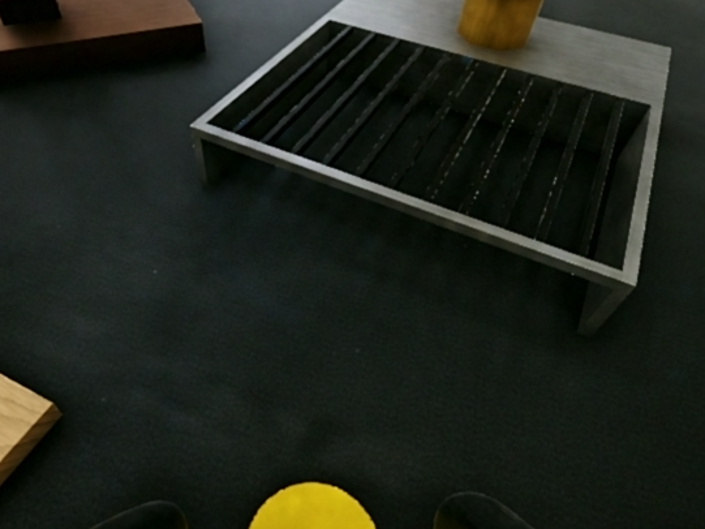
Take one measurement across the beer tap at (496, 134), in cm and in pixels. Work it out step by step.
Real size: about 14.6 cm
Edges: (283, 50), (648, 194)
Apparent size = sqrt((648 - 283)^2 + (194 - 50)^2) = 392 px
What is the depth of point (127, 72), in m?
0.238
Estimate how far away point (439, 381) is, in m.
0.140
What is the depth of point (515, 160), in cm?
20.5
